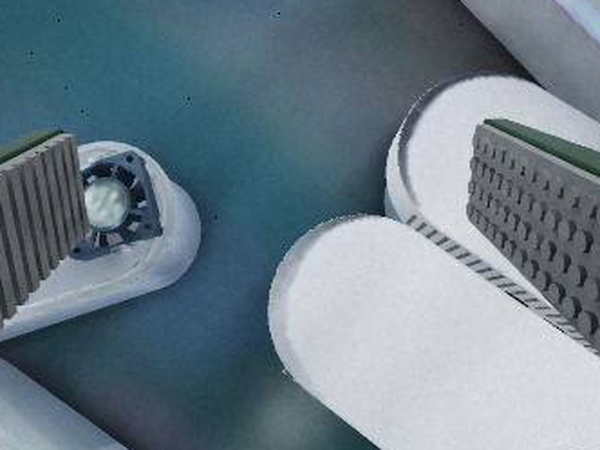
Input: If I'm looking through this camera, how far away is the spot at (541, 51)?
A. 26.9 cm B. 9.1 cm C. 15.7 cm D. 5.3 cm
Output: A
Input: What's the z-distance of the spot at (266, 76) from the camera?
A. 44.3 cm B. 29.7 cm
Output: B
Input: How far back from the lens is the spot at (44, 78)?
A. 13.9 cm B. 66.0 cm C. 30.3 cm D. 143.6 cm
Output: C
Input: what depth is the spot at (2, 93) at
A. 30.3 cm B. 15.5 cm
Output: A
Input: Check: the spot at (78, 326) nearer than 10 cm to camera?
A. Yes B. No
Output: B
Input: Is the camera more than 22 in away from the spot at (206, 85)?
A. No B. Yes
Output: A
